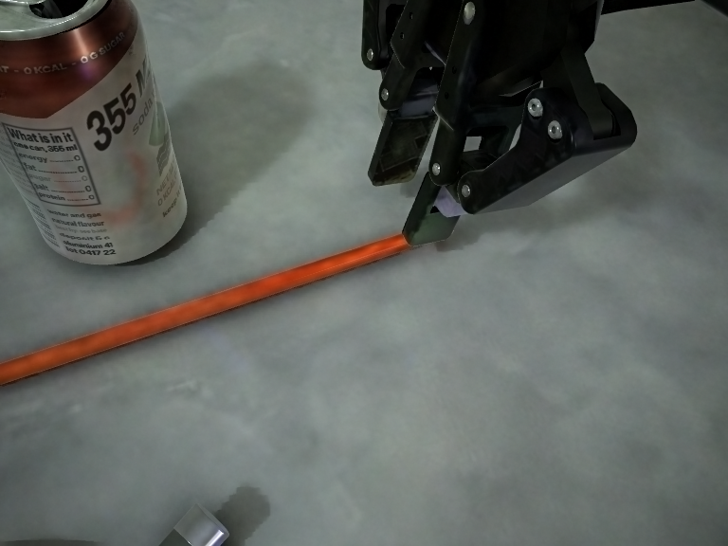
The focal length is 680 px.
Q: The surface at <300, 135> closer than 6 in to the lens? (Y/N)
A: N
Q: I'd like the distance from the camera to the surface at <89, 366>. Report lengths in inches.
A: About 11.0 in
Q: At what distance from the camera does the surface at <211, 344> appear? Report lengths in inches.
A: About 11.3 in
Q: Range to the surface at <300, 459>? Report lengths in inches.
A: About 10.3 in
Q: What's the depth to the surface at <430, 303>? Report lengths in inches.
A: About 12.0 in
